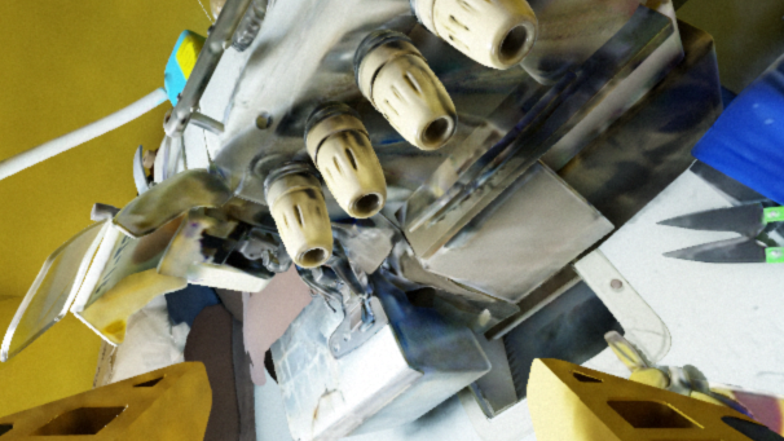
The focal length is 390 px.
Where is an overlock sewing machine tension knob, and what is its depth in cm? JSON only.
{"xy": [305, 211], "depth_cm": 13.5}
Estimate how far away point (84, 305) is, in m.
0.146
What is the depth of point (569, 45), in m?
0.140
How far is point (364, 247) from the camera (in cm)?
20.3
